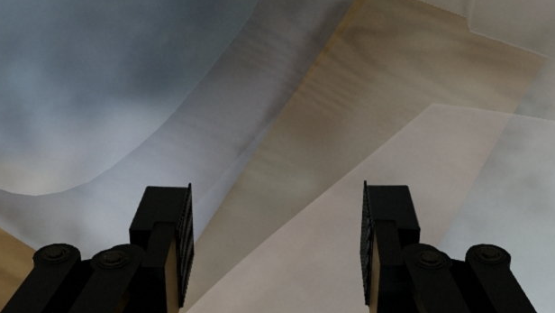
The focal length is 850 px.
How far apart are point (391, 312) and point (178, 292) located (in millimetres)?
40

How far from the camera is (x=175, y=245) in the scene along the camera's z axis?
0.502 feet

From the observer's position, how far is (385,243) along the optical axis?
0.145 meters

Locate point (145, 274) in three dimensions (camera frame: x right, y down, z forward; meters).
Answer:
(-0.022, 0.019, 0.142)

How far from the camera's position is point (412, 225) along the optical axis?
151mm

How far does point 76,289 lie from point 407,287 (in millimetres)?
55

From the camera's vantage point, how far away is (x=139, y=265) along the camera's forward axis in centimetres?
14.2

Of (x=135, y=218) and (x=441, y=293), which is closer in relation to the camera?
(x=441, y=293)

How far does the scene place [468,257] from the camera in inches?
5.57

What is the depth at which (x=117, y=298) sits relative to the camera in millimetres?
134

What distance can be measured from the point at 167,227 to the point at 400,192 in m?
0.044

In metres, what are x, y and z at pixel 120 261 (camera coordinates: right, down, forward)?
(-0.026, 0.017, 0.142)

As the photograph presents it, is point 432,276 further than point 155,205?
No

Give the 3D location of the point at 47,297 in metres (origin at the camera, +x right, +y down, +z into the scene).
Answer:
(-0.036, 0.022, 0.134)

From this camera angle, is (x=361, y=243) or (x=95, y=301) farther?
(x=361, y=243)

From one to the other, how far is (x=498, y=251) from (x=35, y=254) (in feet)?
0.255

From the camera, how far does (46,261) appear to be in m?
0.142

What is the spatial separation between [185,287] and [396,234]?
43 millimetres

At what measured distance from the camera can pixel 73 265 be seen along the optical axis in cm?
14.2

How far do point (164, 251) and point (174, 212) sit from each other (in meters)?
0.013

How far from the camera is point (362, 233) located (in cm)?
16.8
